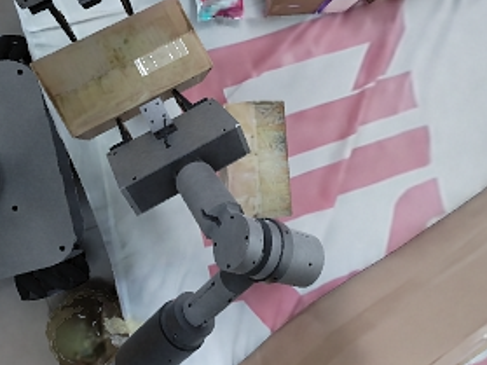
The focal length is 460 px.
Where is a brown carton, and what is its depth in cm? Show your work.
Position in the image: (95, 93)
Endpoints: (52, 105), (195, 33)
Apparent size = √((195 - 52)² + (105 - 33)²) = 160 px
Actual size ≈ 20.9 cm
Depth = focal length × actual size / apparent size = 460 × 20.9 / 160 = 60.1 cm
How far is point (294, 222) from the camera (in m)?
0.980
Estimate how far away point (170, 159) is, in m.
0.497
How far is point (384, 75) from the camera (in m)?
1.023
